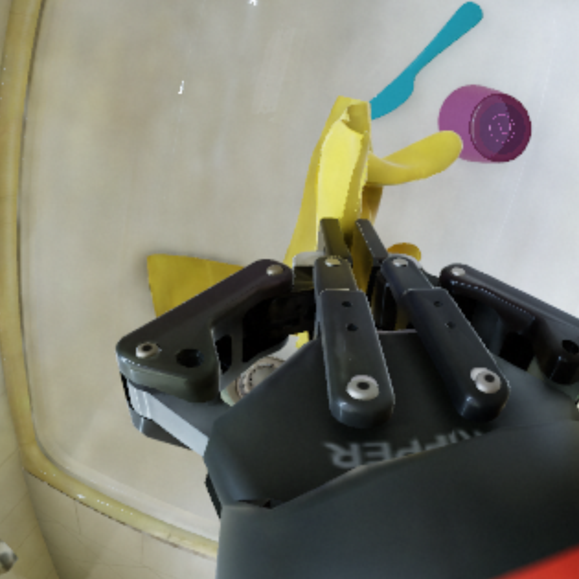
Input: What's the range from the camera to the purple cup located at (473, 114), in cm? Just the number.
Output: 28.1
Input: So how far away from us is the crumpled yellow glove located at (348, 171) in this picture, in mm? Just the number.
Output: 161
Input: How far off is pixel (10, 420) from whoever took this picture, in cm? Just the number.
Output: 40.8
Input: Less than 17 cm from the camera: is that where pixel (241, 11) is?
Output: no
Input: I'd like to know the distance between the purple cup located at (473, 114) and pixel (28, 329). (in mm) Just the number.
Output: 458
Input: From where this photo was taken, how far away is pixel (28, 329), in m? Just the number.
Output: 0.369
